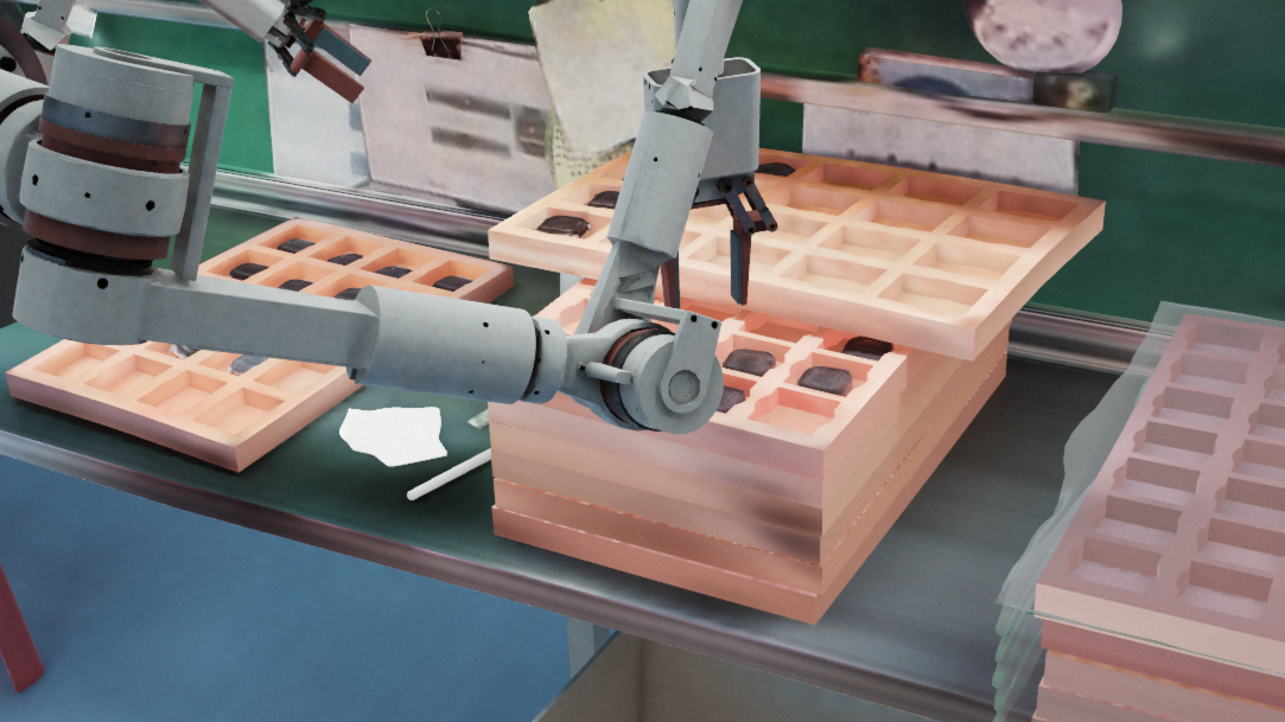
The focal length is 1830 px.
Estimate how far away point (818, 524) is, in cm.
150.5
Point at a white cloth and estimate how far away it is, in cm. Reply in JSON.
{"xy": [401, 432], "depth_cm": 187.9}
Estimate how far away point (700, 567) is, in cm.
158.9
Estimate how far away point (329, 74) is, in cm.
184.5
